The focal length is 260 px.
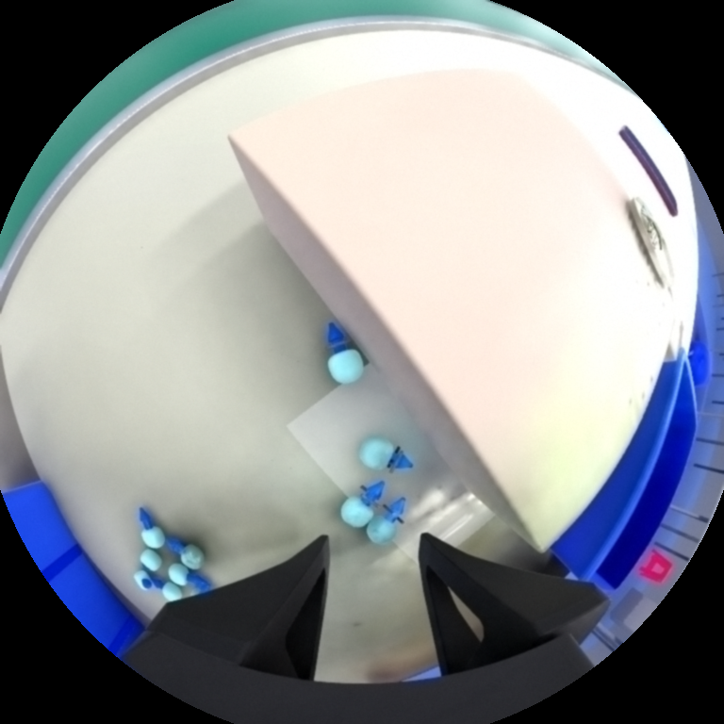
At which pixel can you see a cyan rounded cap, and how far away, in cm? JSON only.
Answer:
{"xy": [357, 514], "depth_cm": 9.4}

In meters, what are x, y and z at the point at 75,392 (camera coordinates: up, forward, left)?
(-0.018, 0.088, 0.166)

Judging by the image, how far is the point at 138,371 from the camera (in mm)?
94

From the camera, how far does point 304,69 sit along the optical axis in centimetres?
10.2

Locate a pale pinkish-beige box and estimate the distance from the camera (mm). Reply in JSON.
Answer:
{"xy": [535, 336], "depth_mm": 51}

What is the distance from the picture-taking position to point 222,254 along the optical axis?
0.325 ft

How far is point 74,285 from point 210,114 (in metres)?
0.138

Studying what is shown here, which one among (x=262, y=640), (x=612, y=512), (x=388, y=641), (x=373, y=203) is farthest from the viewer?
(x=388, y=641)

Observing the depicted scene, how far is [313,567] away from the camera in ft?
0.196

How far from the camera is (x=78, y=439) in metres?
0.087

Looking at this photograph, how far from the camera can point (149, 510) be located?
0.093 meters

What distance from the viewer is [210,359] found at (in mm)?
99

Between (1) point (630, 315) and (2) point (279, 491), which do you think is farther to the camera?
(2) point (279, 491)

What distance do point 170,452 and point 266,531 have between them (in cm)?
5.8

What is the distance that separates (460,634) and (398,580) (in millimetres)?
66

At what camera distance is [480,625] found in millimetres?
114

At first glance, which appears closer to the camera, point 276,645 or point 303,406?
point 276,645

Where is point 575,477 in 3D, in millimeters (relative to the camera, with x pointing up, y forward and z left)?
(-33, 53, -61)

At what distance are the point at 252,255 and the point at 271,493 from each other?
10.3 centimetres
